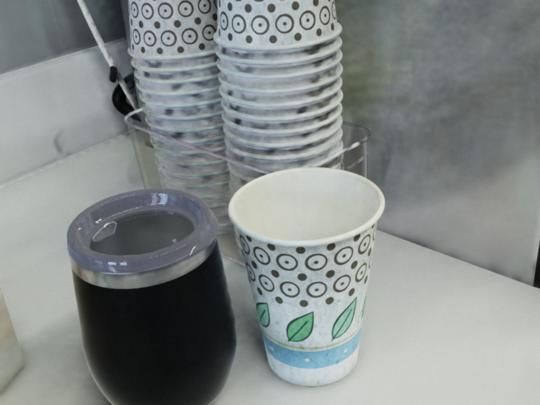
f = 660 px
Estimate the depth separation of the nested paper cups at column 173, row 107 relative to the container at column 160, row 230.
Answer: 15.5 centimetres
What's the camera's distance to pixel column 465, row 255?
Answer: 50.7 centimetres
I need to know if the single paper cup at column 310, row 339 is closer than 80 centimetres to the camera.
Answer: Yes
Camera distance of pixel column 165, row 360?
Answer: 34.2 centimetres
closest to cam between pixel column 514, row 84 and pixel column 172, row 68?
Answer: Pixel column 514, row 84
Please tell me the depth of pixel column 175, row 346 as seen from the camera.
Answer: 34.1 centimetres
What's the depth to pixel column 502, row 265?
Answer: 48.7 centimetres
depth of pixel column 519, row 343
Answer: 42.5 centimetres
